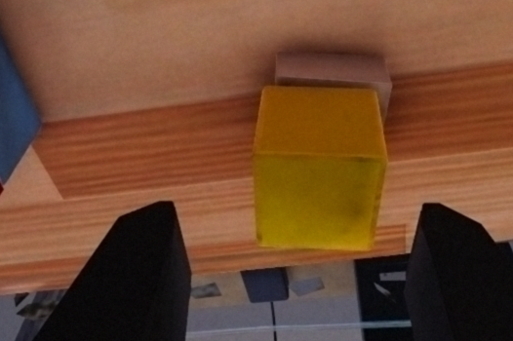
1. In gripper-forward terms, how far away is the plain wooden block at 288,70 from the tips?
around 1.8 inches
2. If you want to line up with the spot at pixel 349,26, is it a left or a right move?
right
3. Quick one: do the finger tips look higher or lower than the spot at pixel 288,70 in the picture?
lower
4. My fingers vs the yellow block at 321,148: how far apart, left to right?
right: 0.2 inches
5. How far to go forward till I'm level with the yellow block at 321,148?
around 0.6 inches
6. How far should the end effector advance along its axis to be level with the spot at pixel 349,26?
around 2.3 inches
